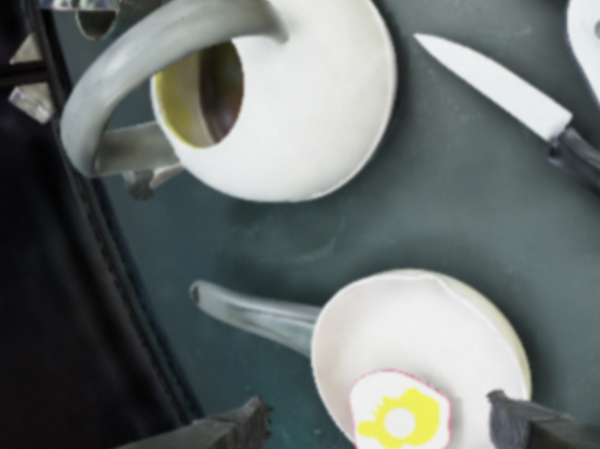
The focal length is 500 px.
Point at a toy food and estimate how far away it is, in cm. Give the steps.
Location: (402, 420)
Edges: (353, 418), (449, 418)
Span in the image = 449 - 353 = 96 px
True span ≈ 5.0 cm
Distance = focal length · true span / span in the image = 500 · 5.0 / 96 = 26.0 cm
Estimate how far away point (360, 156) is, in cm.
22.1
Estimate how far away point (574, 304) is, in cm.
21.8
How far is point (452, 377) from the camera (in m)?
0.258
